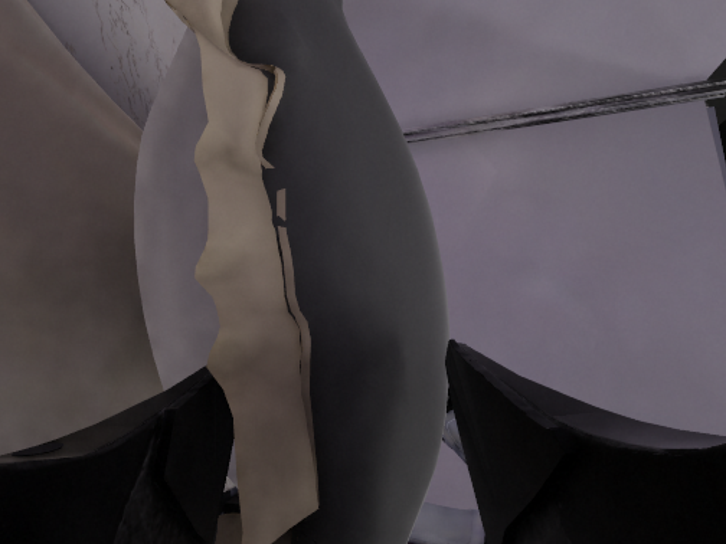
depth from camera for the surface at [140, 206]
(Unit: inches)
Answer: 9.5 in
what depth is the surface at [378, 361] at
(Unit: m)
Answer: 0.144 m
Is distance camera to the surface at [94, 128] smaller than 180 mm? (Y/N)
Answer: N
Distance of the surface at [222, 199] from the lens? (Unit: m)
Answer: 0.124 m
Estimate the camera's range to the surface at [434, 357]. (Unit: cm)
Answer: 18.2 cm
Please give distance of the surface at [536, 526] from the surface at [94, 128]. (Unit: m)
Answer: 0.403 m
